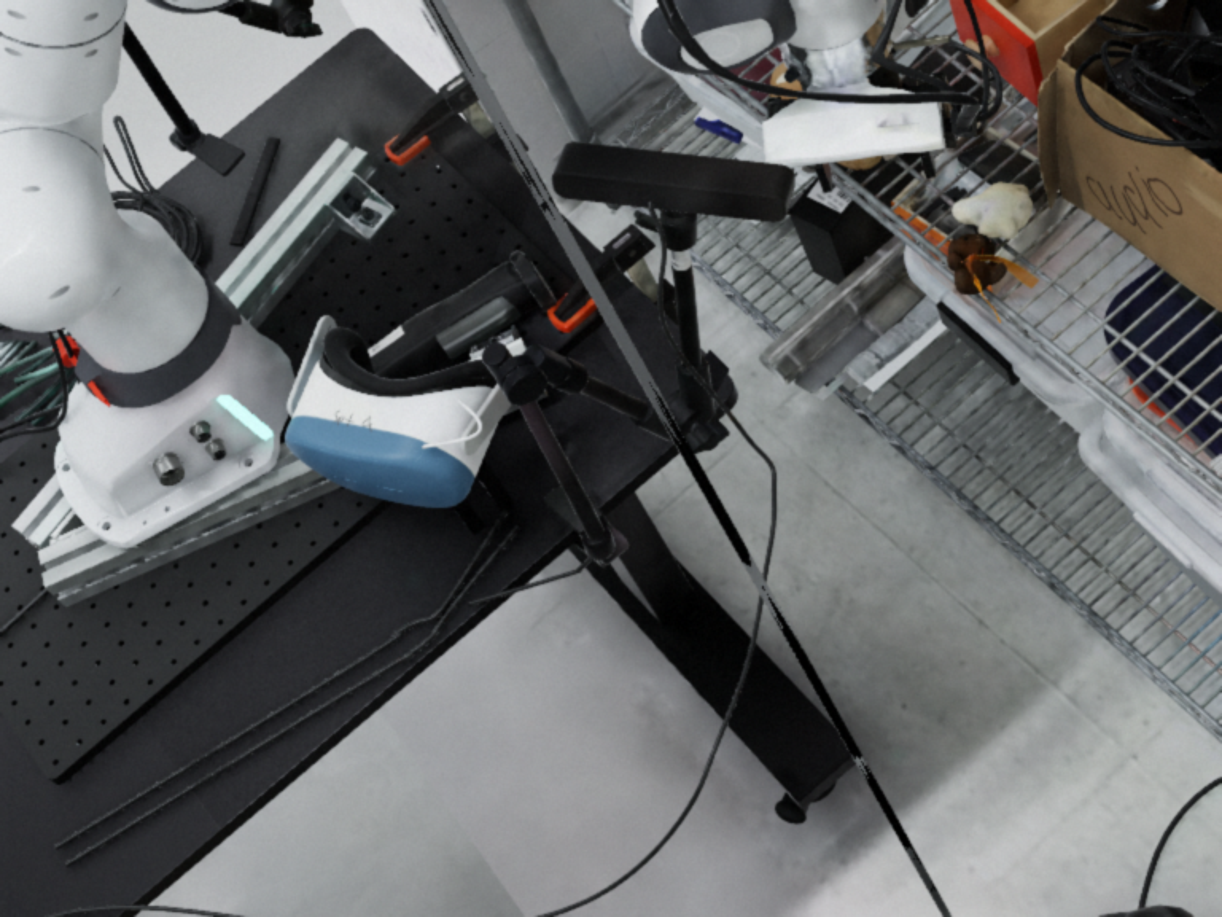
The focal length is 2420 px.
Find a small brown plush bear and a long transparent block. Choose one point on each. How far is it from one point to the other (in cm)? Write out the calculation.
Small brown plush bear: pixel (968, 252), depth ≈ 201.7 cm
Long transparent block: pixel (825, 333), depth ≈ 271.2 cm
Gap across the image ≈ 6.6 cm
Depth gap = 271.2 - 201.7 = 69.5 cm
Total distance = sqrt(gap across the image^2 + depth gap^2) = sqrt(6.6^2 + 69.5^2) = 69.8 cm
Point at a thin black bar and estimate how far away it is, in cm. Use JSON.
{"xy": [250, 202], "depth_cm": 225.9}
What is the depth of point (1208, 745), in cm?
254.2
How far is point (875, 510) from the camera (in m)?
2.79
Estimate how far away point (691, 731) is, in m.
2.73
